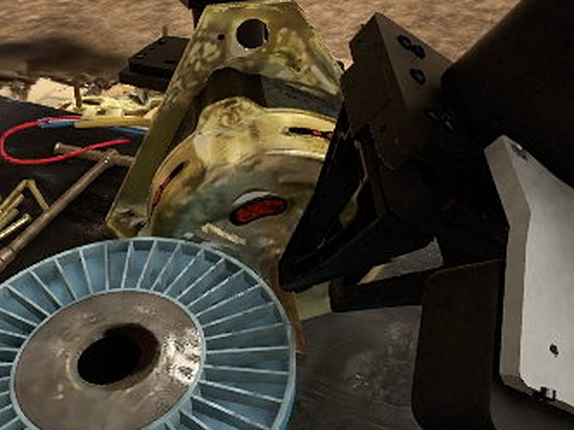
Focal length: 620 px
Question: I'd like the distance from the camera to point (450,290).
Answer: Roughly 159 mm.

Question: depth check: point (128,113) vs point (462,353), which is farther
Answer: The more distant is point (128,113).

Question: I'd like the distance from the camera to point (543,370).
Answer: Close to 140 mm.

Question: Using depth, how far is point (455,365) from point (462,353)?
Answer: The distance is about 3 mm.

Question: Let me check the distance from point (280,40) to point (450,290).
Answer: Estimated: 175 mm.

Question: Is point (424,406) farther from the camera than point (280,40), or is it the other way around?
Answer: Point (280,40), I'd say.

Question: What depth would a depth sensor at the camera report for point (455,365)?
Answer: I'd estimate 149 mm.

